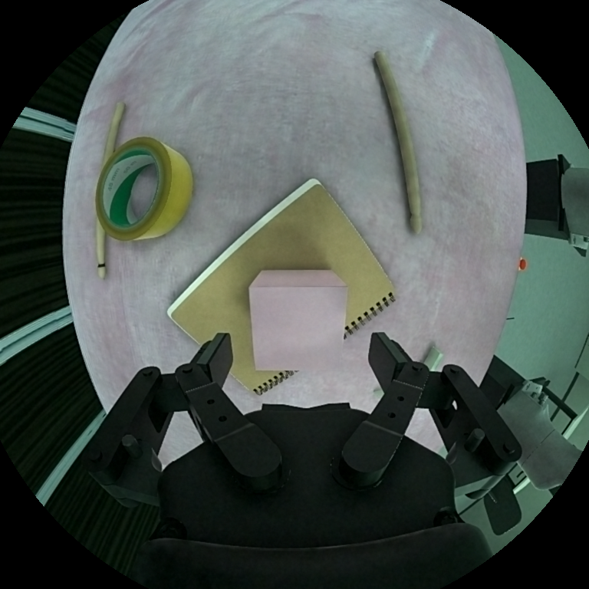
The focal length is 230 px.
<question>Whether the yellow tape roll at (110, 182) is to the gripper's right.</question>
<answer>No</answer>
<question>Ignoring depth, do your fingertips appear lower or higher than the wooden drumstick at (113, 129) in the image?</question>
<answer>Lower</answer>
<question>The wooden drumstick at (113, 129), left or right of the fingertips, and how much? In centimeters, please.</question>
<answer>23.1 to the left</answer>
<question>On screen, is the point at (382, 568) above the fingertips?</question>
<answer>No</answer>
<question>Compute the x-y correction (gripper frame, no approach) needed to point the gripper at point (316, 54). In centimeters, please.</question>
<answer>2.1 to the right and 29.2 up</answer>
